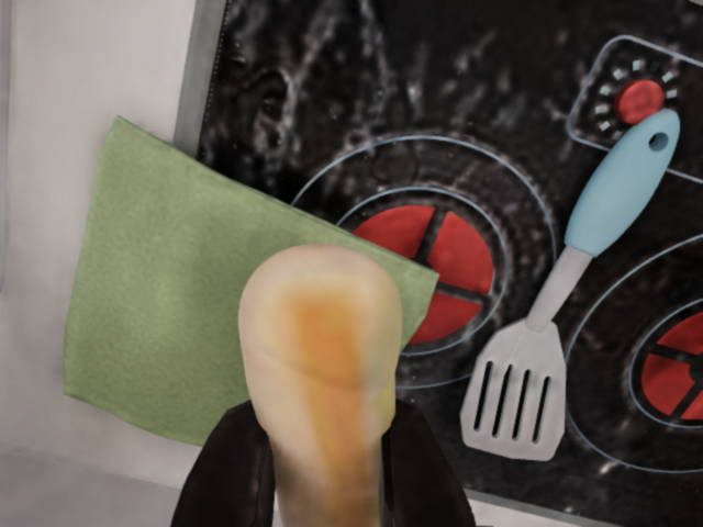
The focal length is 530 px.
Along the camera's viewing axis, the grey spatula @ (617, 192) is 6.0 inches out.
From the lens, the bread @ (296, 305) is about 4.2 inches away.
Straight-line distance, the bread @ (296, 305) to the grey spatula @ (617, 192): 4.0 inches.
